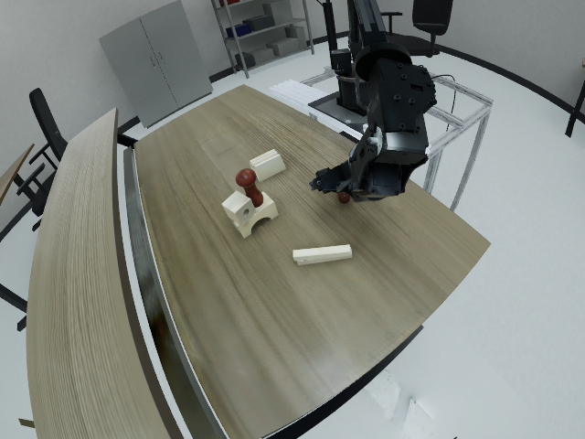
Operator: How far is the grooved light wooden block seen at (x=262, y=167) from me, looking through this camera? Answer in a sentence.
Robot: The grooved light wooden block seen at (x=262, y=167) has a depth from the camera of 0.416 m.
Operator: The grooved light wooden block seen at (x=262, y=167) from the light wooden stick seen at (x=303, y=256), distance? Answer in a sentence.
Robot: The distance separating the grooved light wooden block seen at (x=262, y=167) and the light wooden stick seen at (x=303, y=256) is roughly 0.180 m.
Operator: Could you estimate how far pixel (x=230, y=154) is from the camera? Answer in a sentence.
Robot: The distance from the camera to pixel (x=230, y=154) is 0.505 m.
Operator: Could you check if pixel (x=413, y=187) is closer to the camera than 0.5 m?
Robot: yep
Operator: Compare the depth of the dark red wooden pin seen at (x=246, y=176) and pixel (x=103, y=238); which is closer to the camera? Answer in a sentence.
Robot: Of the dark red wooden pin seen at (x=246, y=176) and pixel (x=103, y=238), the shallower in depth is pixel (x=103, y=238).
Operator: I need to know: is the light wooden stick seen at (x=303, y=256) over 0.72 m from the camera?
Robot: nope
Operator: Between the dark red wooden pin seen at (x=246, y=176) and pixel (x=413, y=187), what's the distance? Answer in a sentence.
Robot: The distance from the dark red wooden pin seen at (x=246, y=176) to pixel (x=413, y=187) is 0.250 m.
